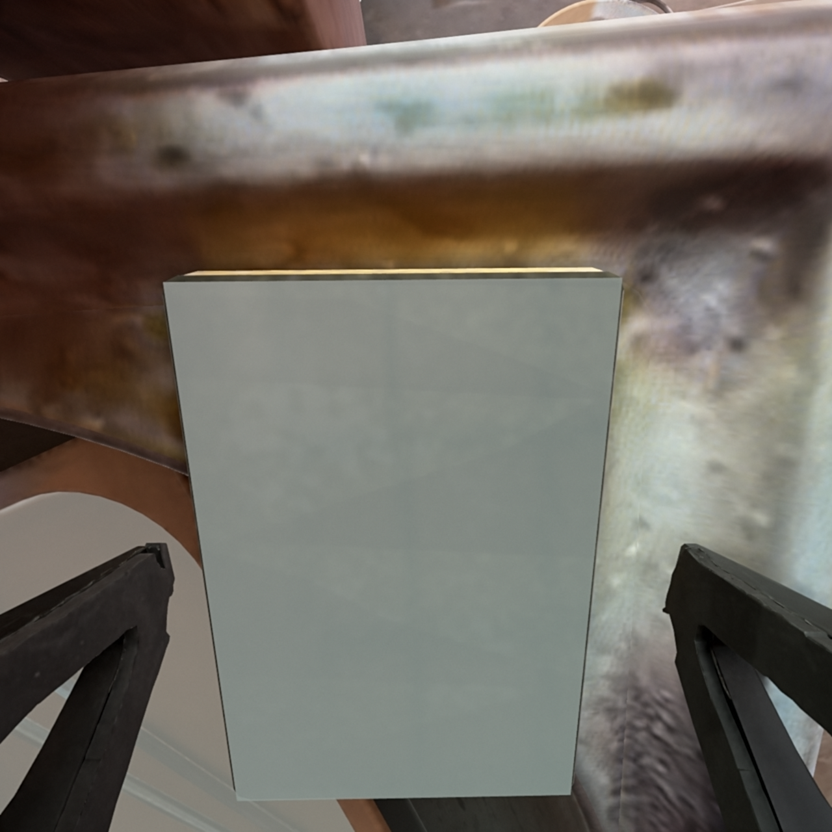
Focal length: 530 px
You're trying to reach the spot at (x=498, y=825). Move left or right?
Answer:
right
Looking through the gripper camera, what's the vertical distance between the gripper's aim line and the spot at (x=744, y=405)? A rough figure will do.
Answer:
up: 0.02 m
How far ahead of your fingertips is the spot at (x=99, y=355), counting only the way the gripper faces? A rough figure will do.
Answer:
0.04 m
Up or down from the gripper's aim in the wrist cam: how far to the spot at (x=99, y=355)? A rough figure will do.
Answer:
up: 0.03 m
To line the tool tip up with the spot at (x=498, y=825), do you move up or down in the image?
Answer:
down
In order to align with the spot at (x=99, y=355), should the arm translate left or right?
Answer:
left
what sideways move puts the gripper in line with the spot at (x=744, y=405)? A rough figure will do.
Answer:
right: 0.07 m
0.09 m forward along the gripper axis — would that still leave it short of the spot at (x=498, y=825)? (yes/no)
Answer:
no
